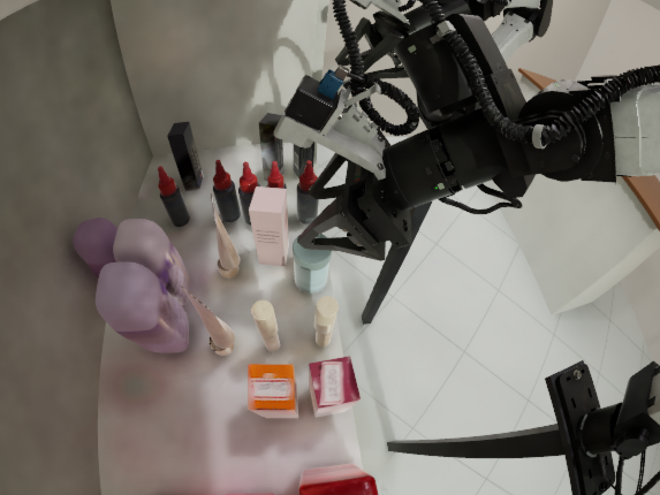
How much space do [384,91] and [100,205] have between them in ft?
1.205

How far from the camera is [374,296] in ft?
3.992

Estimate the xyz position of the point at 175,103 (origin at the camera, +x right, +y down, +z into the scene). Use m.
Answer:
(-0.255, -0.237, 0.425)

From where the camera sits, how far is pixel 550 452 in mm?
298

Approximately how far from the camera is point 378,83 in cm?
18.8

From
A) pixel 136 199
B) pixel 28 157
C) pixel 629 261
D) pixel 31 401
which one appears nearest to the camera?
pixel 31 401

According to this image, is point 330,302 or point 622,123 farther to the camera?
point 330,302

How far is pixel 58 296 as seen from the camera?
0.227 metres

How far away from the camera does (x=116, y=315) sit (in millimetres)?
206

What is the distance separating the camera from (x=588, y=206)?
4.014 feet

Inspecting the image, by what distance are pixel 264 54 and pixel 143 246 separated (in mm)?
330

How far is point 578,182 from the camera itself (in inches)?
49.92

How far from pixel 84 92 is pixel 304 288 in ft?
1.229

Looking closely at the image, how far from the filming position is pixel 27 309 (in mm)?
177

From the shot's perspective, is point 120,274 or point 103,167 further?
point 103,167

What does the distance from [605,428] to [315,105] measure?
454 mm

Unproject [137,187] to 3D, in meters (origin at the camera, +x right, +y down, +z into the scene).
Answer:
(-0.322, -0.101, 0.439)
